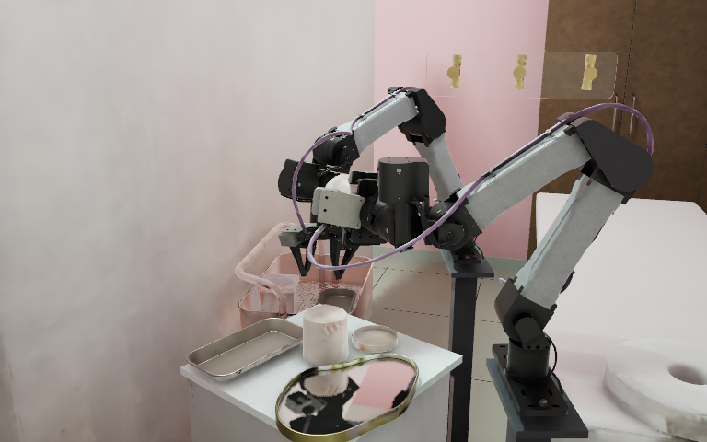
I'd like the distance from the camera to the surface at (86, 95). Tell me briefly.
It's roughly 41.3 inches from the lens.
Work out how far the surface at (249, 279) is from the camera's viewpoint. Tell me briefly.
Roughly 58.3 inches from the viewpoint.
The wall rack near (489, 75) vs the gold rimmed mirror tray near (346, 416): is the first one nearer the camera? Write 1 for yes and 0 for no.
1
